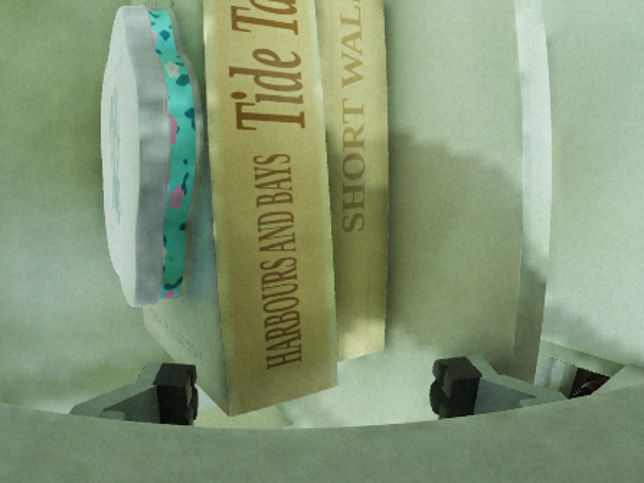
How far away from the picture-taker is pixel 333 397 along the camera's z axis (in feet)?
0.770

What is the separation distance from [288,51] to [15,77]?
0.184 m

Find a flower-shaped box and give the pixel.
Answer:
[140, 104]

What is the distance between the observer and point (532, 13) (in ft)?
0.415

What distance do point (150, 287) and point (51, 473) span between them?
91mm

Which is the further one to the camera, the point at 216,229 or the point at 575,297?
the point at 575,297

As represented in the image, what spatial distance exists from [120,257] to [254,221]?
7.2cm

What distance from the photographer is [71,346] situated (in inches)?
11.27

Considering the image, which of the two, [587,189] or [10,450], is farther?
[587,189]

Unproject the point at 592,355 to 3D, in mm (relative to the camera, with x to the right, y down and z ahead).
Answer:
(210, 92, 334)

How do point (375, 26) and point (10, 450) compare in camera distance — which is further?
point (375, 26)

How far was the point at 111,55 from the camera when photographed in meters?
0.177

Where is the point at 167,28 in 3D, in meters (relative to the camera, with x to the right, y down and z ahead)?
(-0.053, -0.074, 0.151)

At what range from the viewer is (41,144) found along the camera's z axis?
0.245 m

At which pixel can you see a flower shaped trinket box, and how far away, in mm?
(164, 46), 148 mm

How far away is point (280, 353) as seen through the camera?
15.0 cm

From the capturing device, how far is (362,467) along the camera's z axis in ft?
0.261

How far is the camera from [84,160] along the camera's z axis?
262 millimetres

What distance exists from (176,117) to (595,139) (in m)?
0.306
